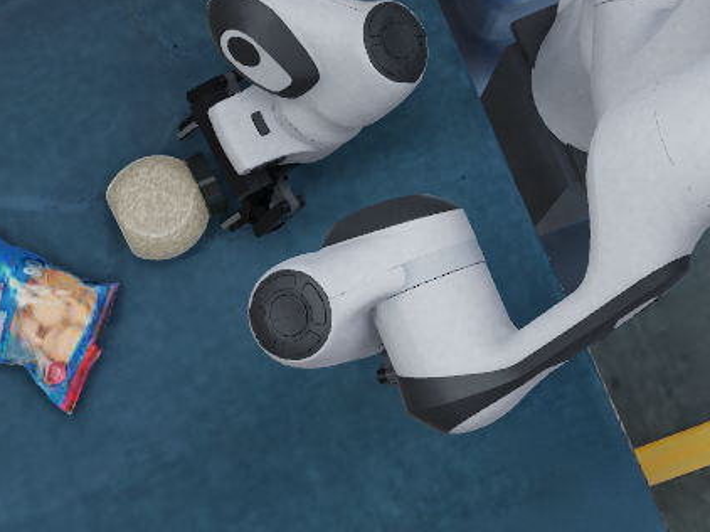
Width across the speckled jar @ [177, 219], please. 0.08 m
If you measured straight from the blue snack bag @ [56, 305] to the speckled jar @ [177, 219] with a ruler, what would you get? 0.14 m
